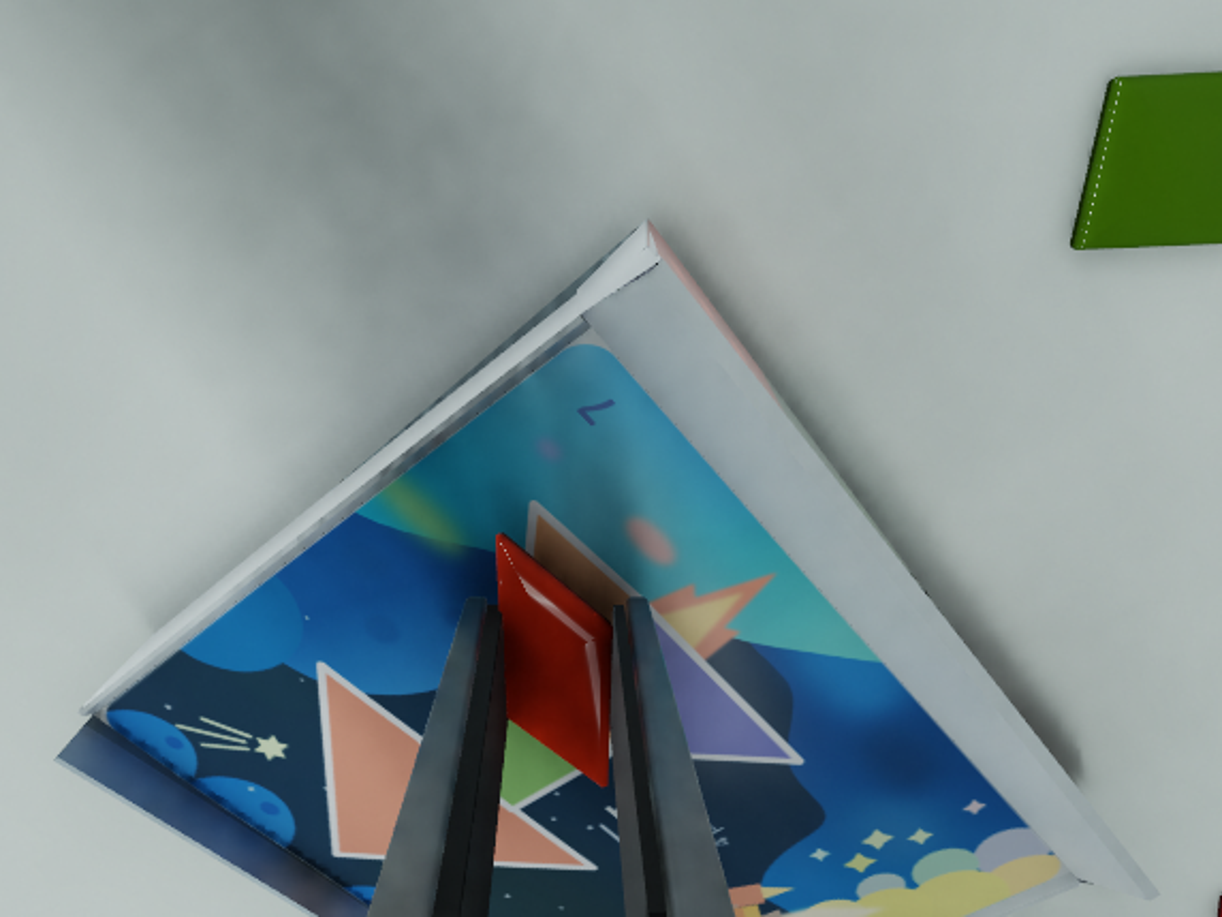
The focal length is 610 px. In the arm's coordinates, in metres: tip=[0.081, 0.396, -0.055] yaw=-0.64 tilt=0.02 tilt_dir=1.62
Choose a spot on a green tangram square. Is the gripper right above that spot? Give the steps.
Green tangram square: at (1199, 193)
Spot straight below the gripper: (557, 637)
Gap right in the picture ≈ 0.118 m
Gap up in the picture ≈ 0.086 m
Picture right, in the arm's axes = (cos(yaw), sin(yaw)) = (cos(-0.64), sin(-0.64)) = (0.802, -0.597)
Picture up, in the arm's axes = (-sin(yaw), cos(yaw)) = (0.597, 0.802)
Move = gap right * picture right + gap up * picture up = 0.118 * (0.802, -0.597) + 0.086 * (0.597, 0.802) = (0.146, -0.001) m
New position = tip + move = (0.081, 0.396) + (0.146, -0.001) = (0.227, 0.395) m
Distance to move = sqrt(0.146^2 + (-0.001)^2) = 0.146 m
Lined up (within 0.02 m)? 0.146 >= 0.02, so no
